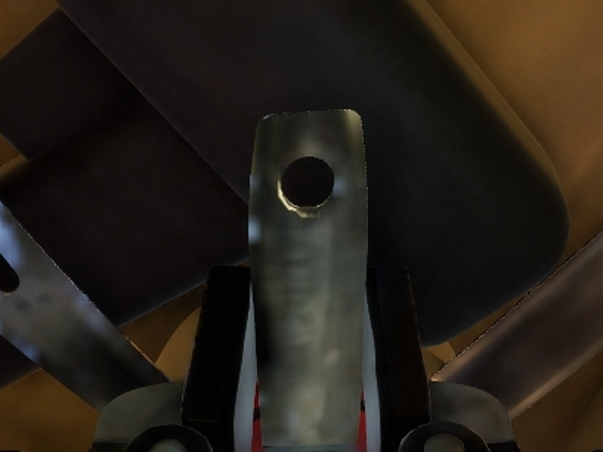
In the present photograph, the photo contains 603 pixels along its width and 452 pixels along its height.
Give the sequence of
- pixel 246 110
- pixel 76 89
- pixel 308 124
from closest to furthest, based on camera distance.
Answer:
1. pixel 308 124
2. pixel 246 110
3. pixel 76 89

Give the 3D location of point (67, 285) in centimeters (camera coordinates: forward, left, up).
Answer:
(18.2, 4.1, -1.1)

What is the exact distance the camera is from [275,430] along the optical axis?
0.182 metres

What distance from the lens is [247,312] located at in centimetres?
15.5

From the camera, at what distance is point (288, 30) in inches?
6.46

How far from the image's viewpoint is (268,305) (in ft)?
0.537

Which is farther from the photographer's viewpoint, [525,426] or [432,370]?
[525,426]

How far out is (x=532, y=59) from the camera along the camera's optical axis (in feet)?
0.693

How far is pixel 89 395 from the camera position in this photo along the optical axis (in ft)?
0.624

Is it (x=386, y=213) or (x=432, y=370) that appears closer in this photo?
(x=386, y=213)

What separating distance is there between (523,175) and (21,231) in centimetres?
8.8

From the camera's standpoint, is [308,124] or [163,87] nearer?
[308,124]

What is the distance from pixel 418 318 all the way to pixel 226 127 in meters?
0.049

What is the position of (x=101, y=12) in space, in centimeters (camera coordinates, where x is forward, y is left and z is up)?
(16.6, 3.2, 3.4)

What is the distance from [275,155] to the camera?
15.0 centimetres

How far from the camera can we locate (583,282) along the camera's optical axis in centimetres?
18.5

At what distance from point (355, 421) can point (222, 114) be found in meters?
0.059

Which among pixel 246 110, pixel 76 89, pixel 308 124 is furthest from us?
pixel 76 89

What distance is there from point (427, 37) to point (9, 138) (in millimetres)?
84

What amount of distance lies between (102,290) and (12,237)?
1.10 inches

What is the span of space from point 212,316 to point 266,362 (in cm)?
2.0

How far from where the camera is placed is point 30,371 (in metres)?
0.218

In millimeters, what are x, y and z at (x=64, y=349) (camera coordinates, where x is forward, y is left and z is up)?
(186, 43, -22)
